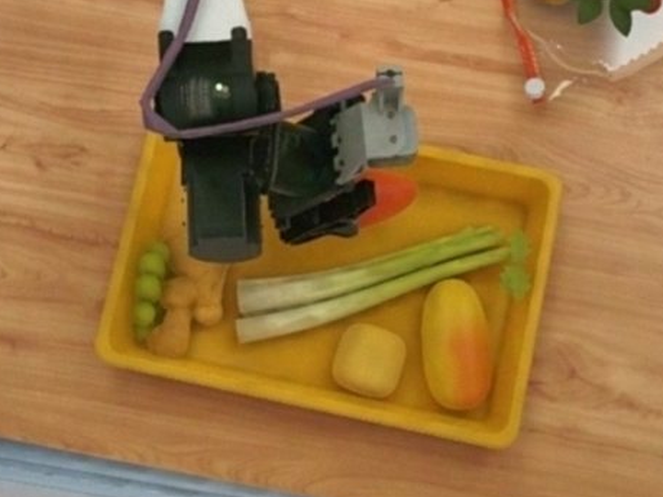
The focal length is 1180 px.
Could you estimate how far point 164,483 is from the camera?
1107 mm

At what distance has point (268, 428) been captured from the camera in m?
1.10

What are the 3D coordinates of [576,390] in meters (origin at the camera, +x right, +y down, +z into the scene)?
(0.228, 0.132, 1.099)

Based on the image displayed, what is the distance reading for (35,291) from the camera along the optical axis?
1.12m

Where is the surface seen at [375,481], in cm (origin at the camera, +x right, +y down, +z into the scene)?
(4.1, 21.5, 108.6)

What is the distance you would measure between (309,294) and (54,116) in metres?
0.31

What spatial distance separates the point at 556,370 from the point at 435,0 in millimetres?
380

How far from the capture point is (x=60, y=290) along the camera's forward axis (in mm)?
1120

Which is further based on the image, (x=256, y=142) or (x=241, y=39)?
(x=256, y=142)

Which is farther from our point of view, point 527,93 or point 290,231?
point 527,93

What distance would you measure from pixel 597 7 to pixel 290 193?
0.38m

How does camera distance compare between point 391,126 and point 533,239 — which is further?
point 533,239

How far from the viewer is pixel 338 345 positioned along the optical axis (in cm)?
110.6

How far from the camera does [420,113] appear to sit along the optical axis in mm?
1147

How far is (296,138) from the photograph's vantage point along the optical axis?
93.5 cm

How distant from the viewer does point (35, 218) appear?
44.60 inches

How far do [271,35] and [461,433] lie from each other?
0.43m
